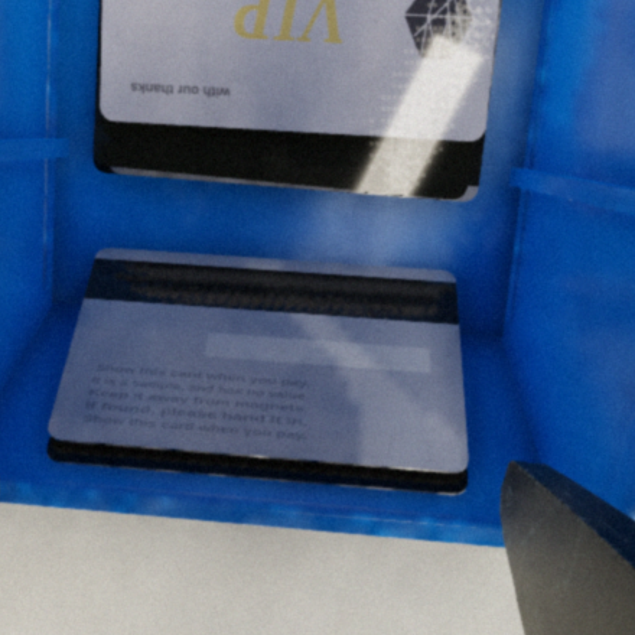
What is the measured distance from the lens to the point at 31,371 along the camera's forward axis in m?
0.201

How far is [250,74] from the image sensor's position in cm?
19.8

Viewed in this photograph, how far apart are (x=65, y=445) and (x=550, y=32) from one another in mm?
136

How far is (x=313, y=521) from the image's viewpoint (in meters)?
0.176

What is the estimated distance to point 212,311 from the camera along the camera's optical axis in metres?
0.204

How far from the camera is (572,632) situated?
0.123 m

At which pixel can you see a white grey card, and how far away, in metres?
(292,384), 0.192 metres

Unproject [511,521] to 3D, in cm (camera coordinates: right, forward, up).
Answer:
(3.1, 15.0, -3.3)

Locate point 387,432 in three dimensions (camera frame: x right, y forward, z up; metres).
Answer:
(0.014, 0.186, -0.023)

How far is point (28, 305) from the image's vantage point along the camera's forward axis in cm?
20.5

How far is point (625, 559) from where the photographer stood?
0.350ft

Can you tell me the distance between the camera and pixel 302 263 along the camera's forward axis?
21.5 centimetres
